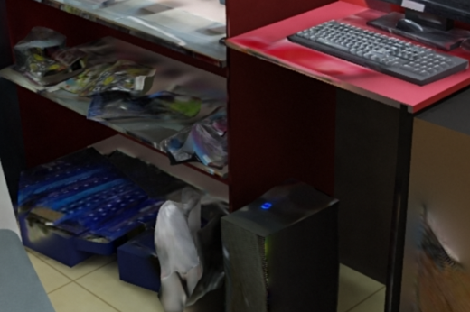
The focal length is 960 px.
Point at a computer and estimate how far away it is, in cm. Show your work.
Location: (272, 252)
Opposite edges: (224, 275), (338, 273)
Size in the image = √((338 - 224)² + (275 - 273)²) = 114 px
Physical size ≈ 32.8 cm
Depth = focal length · physical size / size in the image = 960 · 32.8 / 114 = 276.2 cm
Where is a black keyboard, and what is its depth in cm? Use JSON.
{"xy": [394, 60], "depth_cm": 229.0}
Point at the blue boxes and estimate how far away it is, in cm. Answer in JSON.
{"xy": [44, 203], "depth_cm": 327.9}
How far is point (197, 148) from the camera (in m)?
2.718
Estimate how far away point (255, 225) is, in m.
2.540
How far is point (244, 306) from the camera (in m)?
2.650
